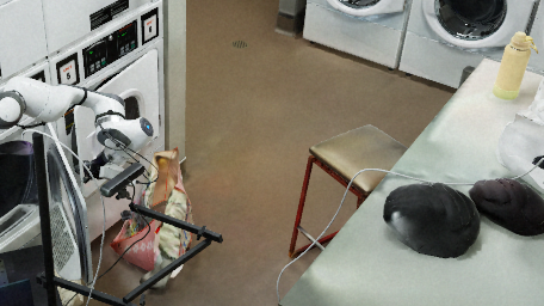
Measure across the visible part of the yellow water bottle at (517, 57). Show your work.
Actual span ~ 25.1 cm
Endpoints: (498, 97), (528, 36)
Span in the image = sqrt((528 - 498)**2 + (97 - 36)**2) = 68 px
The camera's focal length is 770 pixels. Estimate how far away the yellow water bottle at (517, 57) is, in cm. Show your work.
Distance from the camera = focal length * actual span / span in the image = 770 * 25.1 / 68 = 284.2 cm
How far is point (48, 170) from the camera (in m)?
3.07
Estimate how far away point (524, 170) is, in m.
2.52
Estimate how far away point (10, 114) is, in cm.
211.7
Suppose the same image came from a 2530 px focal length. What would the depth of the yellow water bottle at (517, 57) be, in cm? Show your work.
Distance from the camera = focal length * actual span / span in the image = 2530 * 25.1 / 68 = 933.9 cm
